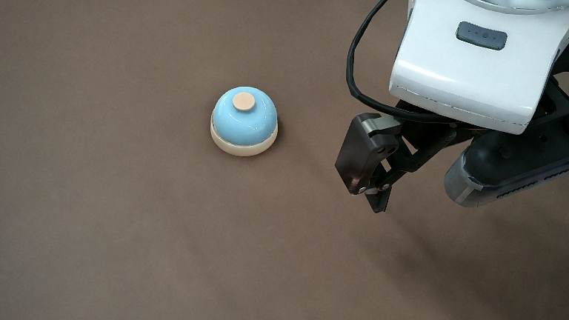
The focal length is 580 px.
Input: Report the depth value at the blue bell at pixel <238, 121>.
Output: 52.6 cm
Input: Report the depth value at the surface at <206, 199>.
Output: 52.3 cm
Input: Report the depth value at the surface at <301, 168>.
Output: 54.5 cm
Input: Report the depth value at the surface at <549, 264>.
Output: 50.5 cm
Input: Report the depth value at the surface at <517, 177>.
Output: 27.0 cm
Input: Report the depth value at the surface at <347, 112>.
Output: 58.2 cm
Input: what is distance of the surface at <197, 31> to the camera
Output: 63.1 cm
